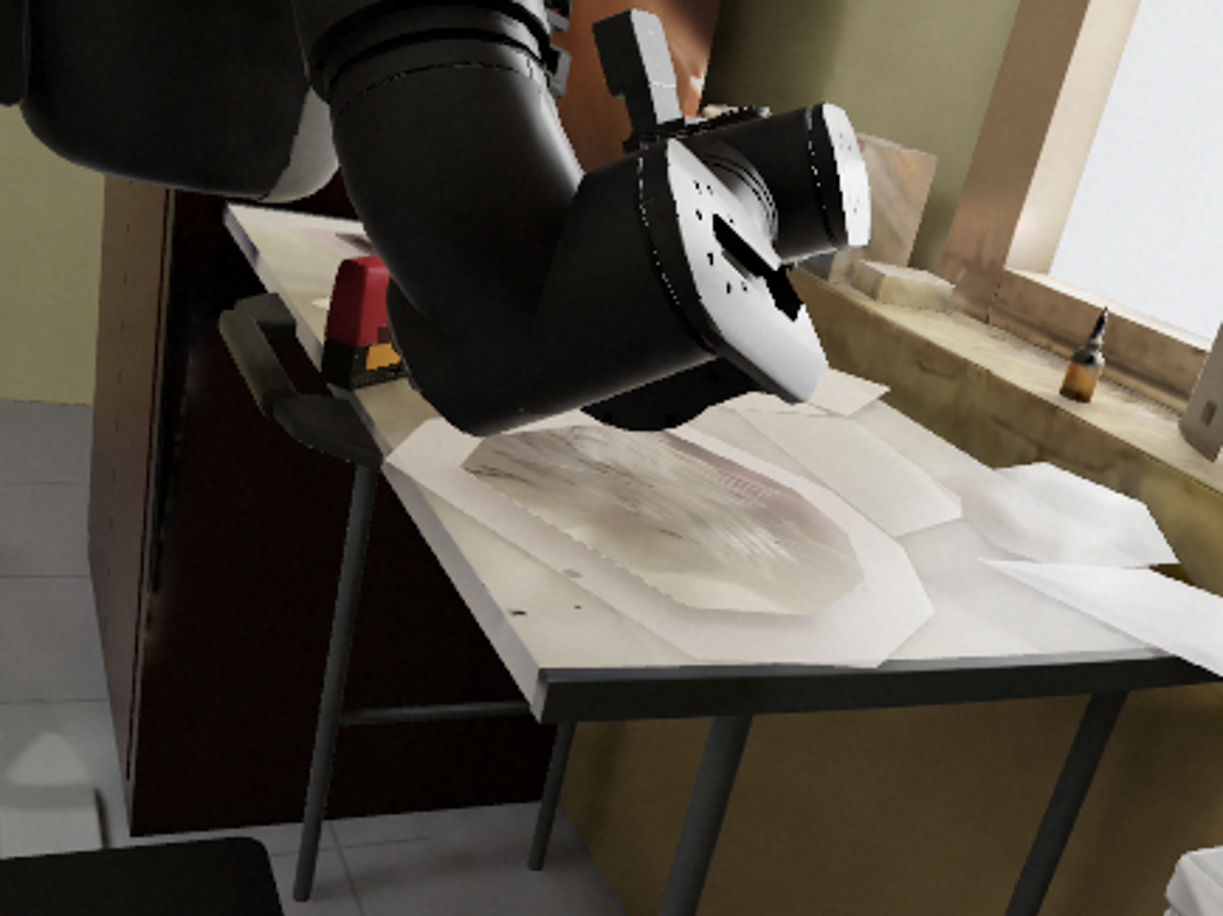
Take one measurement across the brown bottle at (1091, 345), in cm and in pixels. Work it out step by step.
True span ~ 9.0 cm
Endpoints: (1074, 399), (1105, 304)
Span in pixels = sqrt((1105 - 1074)**2 + (399 - 304)**2) = 100 px
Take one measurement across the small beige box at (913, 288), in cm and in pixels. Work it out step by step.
True span ~ 11.2 cm
Endpoints: (854, 278), (951, 295)
Span in pixels = sqrt((951 - 854)**2 + (295 - 278)**2) = 98 px
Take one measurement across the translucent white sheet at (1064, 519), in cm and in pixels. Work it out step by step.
True span ~ 19.1 cm
Endpoints: (936, 476), (1174, 556)
Span in pixels = sqrt((1174 - 936)**2 + (556 - 476)**2) = 251 px
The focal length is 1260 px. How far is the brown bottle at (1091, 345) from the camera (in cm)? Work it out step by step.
Depth = focal length * true span / span in pixels = 1260 * 9.0 / 100 = 113.4 cm
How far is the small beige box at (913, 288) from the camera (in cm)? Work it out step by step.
Depth = focal length * true span / span in pixels = 1260 * 11.2 / 98 = 144.0 cm
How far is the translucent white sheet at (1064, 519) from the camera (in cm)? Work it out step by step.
Depth = focal length * true span / span in pixels = 1260 * 19.1 / 251 = 95.9 cm
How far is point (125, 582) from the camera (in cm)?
173.0
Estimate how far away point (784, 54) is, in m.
1.81
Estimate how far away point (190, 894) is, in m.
1.20
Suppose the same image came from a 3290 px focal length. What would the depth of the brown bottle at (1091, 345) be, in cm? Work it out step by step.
Depth = focal length * true span / span in pixels = 3290 * 9.0 / 100 = 296.1 cm
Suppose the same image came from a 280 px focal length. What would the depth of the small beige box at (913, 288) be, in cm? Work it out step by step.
Depth = focal length * true span / span in pixels = 280 * 11.2 / 98 = 32.0 cm
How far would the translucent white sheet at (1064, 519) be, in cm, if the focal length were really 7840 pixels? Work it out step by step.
Depth = focal length * true span / span in pixels = 7840 * 19.1 / 251 = 596.6 cm
